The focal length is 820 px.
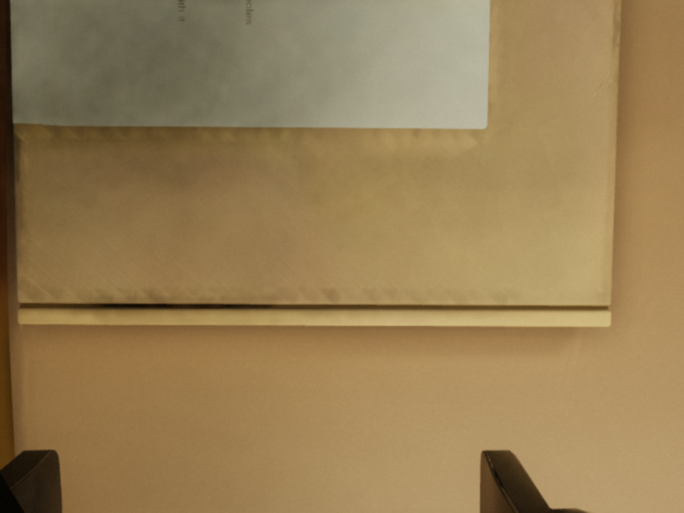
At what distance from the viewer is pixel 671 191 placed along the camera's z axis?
0.245 metres

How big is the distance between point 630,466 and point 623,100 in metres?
0.111

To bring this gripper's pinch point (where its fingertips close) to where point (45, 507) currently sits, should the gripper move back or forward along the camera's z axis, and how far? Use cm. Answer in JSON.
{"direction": "back", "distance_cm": 2.4}

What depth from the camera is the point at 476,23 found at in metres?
0.217

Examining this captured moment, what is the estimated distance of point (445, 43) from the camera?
21.7cm

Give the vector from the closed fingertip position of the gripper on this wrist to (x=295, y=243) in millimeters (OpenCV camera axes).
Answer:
(3, -52, 39)

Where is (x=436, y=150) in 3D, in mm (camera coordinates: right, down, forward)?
(26, -29, 219)

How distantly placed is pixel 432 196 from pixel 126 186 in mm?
82

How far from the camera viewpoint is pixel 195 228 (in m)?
0.219

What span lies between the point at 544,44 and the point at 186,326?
131mm

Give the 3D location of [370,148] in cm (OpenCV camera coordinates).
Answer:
(0.8, -2.9, 21.9)

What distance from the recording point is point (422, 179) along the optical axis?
22.0 centimetres

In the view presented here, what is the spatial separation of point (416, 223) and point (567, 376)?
72 millimetres

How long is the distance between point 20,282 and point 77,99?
0.169 feet

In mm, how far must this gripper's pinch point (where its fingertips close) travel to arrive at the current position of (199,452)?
75

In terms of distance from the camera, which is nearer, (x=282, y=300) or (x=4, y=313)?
(x=282, y=300)

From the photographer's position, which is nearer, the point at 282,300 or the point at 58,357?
the point at 282,300

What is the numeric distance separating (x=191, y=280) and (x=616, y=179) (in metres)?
0.129

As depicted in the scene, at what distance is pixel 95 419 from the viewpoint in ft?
0.815

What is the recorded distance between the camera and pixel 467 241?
0.221m

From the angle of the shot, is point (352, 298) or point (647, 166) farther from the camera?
point (647, 166)

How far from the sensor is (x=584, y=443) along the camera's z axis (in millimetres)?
250

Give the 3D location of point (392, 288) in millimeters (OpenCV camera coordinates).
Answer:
(14, 9, 222)

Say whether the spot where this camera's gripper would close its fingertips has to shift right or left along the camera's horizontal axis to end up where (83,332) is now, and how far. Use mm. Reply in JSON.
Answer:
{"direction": "left", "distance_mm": 63}

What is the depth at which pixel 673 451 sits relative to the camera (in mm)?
250
